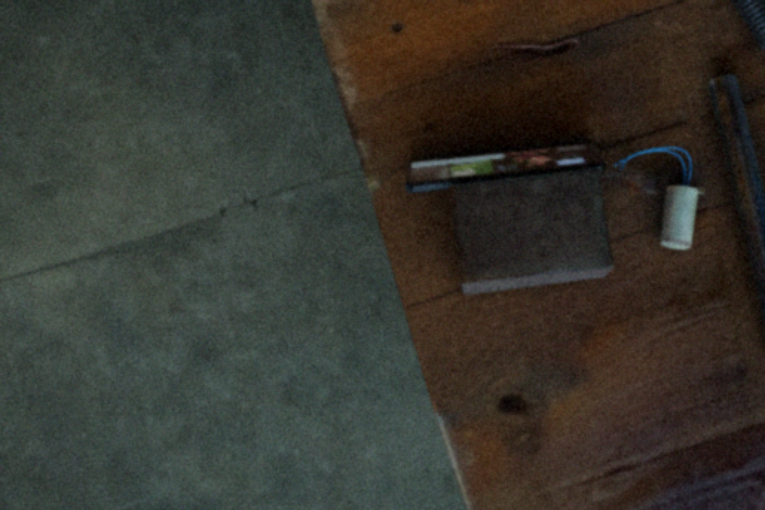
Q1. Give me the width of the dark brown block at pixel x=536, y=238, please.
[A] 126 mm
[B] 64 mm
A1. A

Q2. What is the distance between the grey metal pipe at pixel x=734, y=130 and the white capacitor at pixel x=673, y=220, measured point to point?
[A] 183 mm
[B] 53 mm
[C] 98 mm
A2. C

